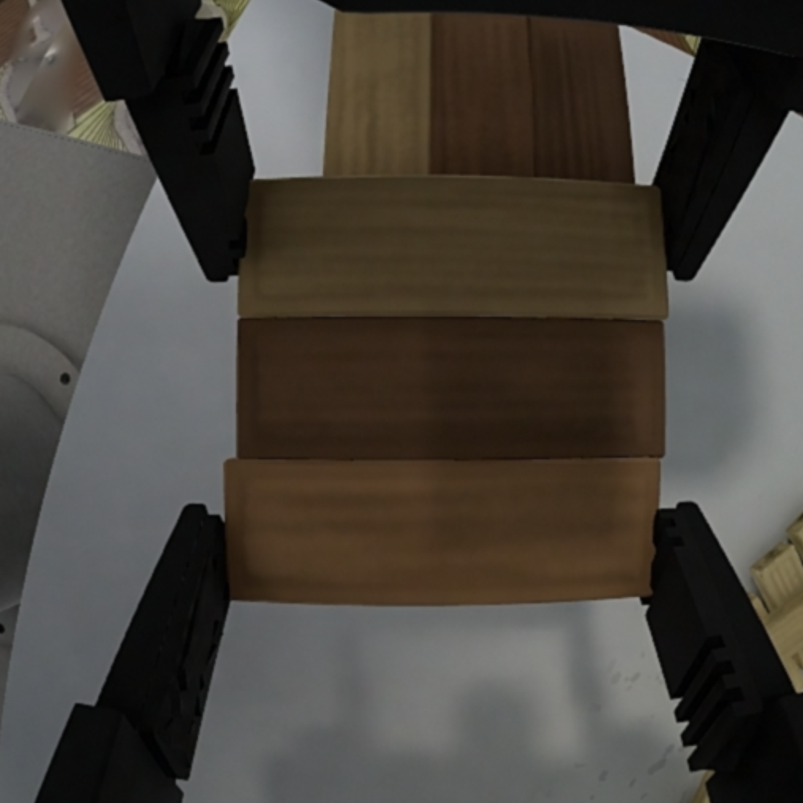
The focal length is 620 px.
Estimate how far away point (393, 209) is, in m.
0.091
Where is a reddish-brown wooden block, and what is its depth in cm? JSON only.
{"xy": [548, 547], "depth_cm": 8.9}
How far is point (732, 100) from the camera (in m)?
0.065
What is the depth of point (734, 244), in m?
0.200
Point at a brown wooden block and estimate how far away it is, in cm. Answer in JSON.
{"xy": [607, 414], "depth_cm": 9.2}
